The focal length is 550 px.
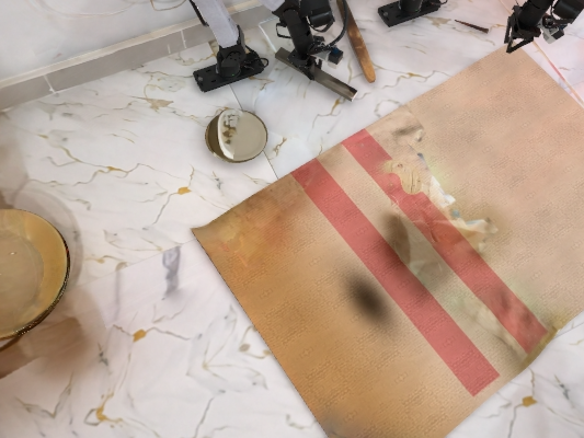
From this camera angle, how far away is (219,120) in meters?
1.49

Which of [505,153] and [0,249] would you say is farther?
[505,153]

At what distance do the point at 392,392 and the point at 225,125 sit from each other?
0.80 m

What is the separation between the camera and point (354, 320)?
1.33 metres

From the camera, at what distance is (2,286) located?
127.8 centimetres

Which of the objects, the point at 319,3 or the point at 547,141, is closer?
the point at 319,3

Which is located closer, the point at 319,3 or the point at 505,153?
the point at 319,3

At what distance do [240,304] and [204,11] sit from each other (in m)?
0.72

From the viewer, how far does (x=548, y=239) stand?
4.703ft

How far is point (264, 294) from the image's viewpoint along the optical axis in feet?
4.43

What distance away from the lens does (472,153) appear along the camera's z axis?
60.24 inches

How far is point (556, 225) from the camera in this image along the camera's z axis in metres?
1.45

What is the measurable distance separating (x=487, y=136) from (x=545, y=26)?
0.32m

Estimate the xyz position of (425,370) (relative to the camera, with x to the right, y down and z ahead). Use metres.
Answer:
(0.314, 0.356, 1.288)

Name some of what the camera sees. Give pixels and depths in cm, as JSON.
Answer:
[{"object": "brown wooden handle", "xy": [354, 43], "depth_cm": 164.3}, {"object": "shallow round dish", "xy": [242, 135], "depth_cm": 147.8}, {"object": "dark bar", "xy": [322, 80], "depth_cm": 157.1}]

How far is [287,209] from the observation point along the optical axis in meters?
1.44

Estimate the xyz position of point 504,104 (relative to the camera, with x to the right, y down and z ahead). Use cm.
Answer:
(62.1, -33.5, 160.1)

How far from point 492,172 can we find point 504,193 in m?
0.07
